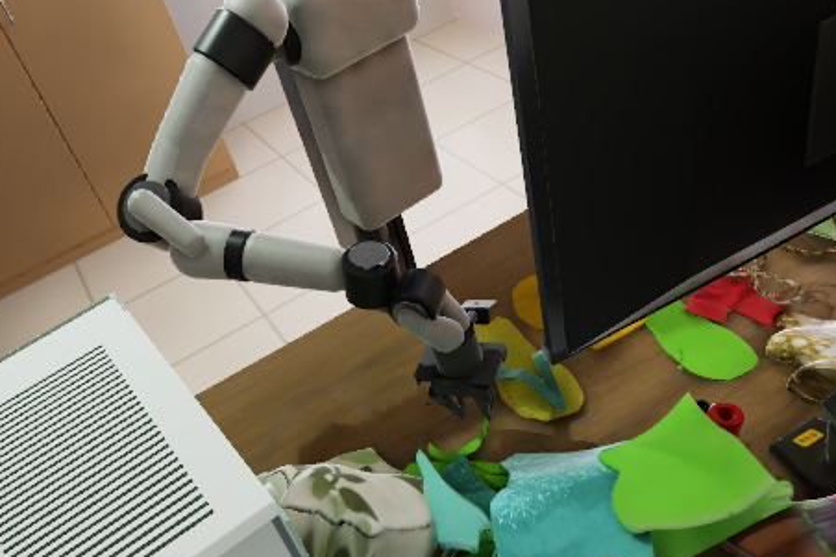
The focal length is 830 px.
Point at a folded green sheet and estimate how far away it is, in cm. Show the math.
Position in the image: (659, 482)
Opposite edges: (621, 525), (744, 446)
Apparent size = sqrt((744 - 621)^2 + (525 - 446)^2) = 146 px
Real size ≈ 14.6 cm
Distance = focal length * real size / apparent size = 830 * 14.6 / 146 = 83.0 cm
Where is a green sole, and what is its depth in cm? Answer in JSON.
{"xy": [676, 332], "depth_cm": 112.6}
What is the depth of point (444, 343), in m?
0.946
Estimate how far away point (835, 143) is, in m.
0.621
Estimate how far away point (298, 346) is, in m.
1.324
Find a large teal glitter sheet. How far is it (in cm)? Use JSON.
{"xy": [537, 528], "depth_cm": 86.2}
